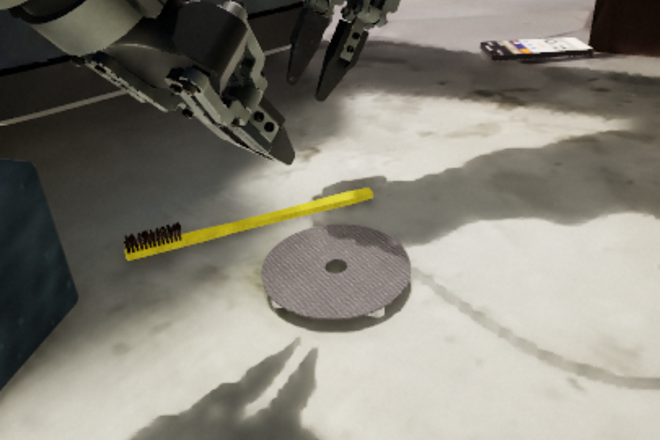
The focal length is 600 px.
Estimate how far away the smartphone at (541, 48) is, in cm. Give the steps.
Physical size ≈ 14.2 cm
Endpoints: (484, 51), (589, 46)
Apparent size = √((589 − 484)² + (51 − 46)²) = 105 px
Depth = focal length × physical size / apparent size = 600 × 14.2 / 105 = 81.1 cm
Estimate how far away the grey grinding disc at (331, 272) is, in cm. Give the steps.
Physical size ≈ 10.4 cm
Endpoints: (261, 272), (410, 272)
Apparent size = 410 − 261 = 149 px
Depth = focal length × physical size / apparent size = 600 × 10.4 / 149 = 41.9 cm
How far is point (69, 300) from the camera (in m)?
0.40
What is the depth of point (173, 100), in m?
0.29
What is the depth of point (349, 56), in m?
0.43
